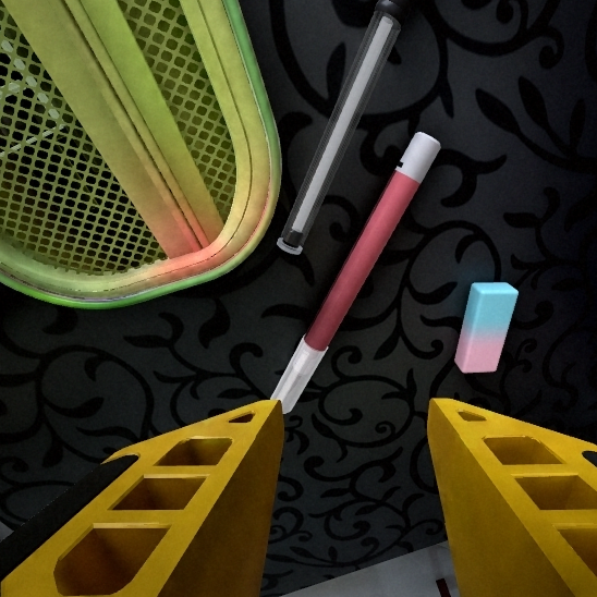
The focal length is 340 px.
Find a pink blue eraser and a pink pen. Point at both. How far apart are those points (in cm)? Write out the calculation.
Pink blue eraser: pixel (472, 346), depth ~ 16.8 cm
Pink pen: pixel (375, 234), depth ~ 13.7 cm
Difference in the image plane ~ 7.2 cm
Depth difference = 16.8 - 13.7 = 3.1 cm
Distance = sqrt(difference in the image plane**2 + depth difference**2) = sqrt(7.2**2 + 3.1**2) = 7.8 cm
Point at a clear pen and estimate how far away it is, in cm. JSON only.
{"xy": [300, 218], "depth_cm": 13.1}
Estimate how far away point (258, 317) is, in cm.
15.8
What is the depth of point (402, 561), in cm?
105.4
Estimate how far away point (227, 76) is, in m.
0.090
